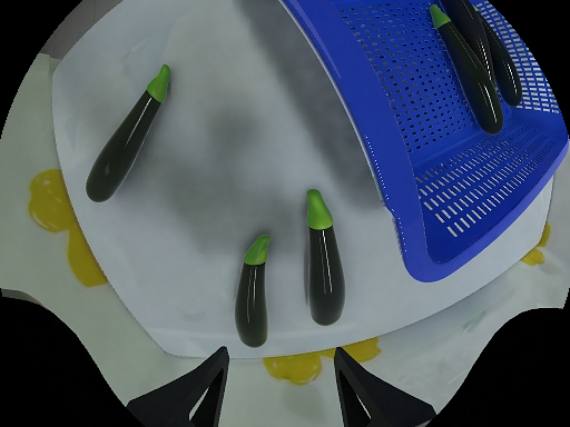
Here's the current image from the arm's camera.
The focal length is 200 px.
The camera depth at the eggplant at (251, 328) is 21.4 centimetres.
From where the picture was taken, the blue plastic basket at (361, 98) is about 7.1 centimetres away.
From the camera's viewpoint, the farther of the point at (215, 391) and the point at (509, 250) is the point at (509, 250).
The point at (125, 51) and the point at (336, 180) sit about 30.0 centimetres from each other.
The eggplant at (251, 328) lies at a distance from the blue plastic basket at (361, 98) of about 24.6 centimetres.
The z-distance from the camera to the point at (195, 260) is 22.9 centimetres.
